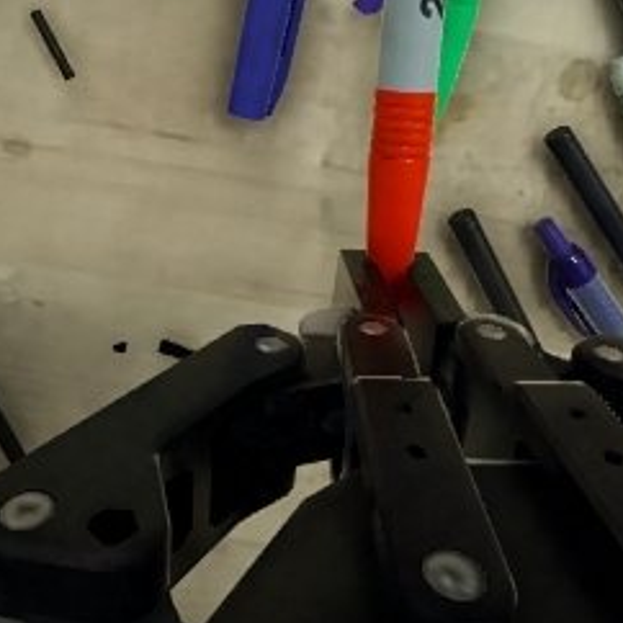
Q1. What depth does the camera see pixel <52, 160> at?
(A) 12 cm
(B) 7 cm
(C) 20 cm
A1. (C)

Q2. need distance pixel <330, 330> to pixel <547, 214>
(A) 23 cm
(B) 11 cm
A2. (B)

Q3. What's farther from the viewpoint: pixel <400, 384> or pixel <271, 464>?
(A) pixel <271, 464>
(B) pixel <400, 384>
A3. (A)

